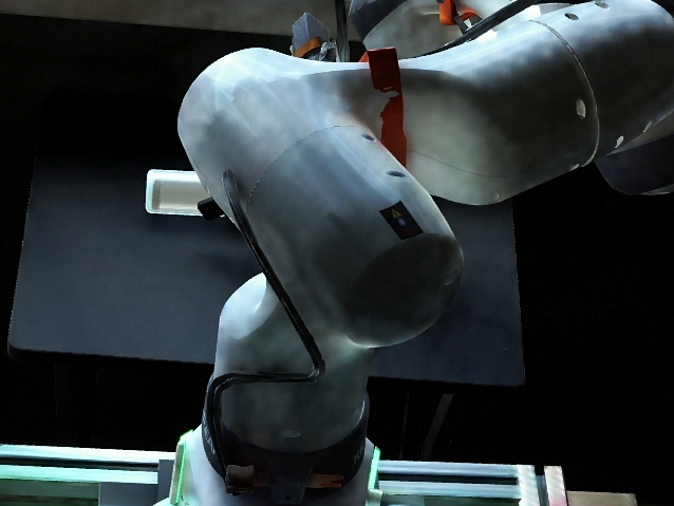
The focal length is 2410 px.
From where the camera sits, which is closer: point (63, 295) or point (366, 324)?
point (366, 324)

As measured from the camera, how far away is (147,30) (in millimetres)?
2440

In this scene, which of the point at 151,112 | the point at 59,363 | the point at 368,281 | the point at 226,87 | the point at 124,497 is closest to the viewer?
the point at 368,281

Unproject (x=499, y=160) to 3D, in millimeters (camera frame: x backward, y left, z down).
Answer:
(-1625, -109, -63)

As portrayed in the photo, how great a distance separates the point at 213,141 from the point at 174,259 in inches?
28.13

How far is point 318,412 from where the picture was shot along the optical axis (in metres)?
1.68

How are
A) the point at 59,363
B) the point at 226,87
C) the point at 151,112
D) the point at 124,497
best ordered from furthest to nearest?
the point at 151,112 → the point at 59,363 → the point at 124,497 → the point at 226,87

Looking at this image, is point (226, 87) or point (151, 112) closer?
point (226, 87)

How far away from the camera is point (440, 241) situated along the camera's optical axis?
1536 mm

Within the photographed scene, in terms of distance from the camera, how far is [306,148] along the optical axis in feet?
5.15

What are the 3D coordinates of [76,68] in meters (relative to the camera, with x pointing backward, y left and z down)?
(-2.472, 0.268, -0.190)

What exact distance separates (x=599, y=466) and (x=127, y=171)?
78.9cm

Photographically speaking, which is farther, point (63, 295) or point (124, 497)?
point (63, 295)

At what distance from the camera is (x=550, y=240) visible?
8.666ft

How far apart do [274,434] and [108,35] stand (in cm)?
85.0

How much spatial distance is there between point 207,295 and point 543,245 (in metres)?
0.51

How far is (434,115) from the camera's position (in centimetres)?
162.7

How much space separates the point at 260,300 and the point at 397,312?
0.16 metres

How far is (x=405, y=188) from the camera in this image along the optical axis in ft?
5.09

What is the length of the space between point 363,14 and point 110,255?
36.3 cm

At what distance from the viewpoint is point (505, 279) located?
234.6 centimetres

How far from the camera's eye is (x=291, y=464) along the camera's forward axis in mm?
1701

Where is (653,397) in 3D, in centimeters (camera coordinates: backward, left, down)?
(-281.1, -36.9, 16.9)
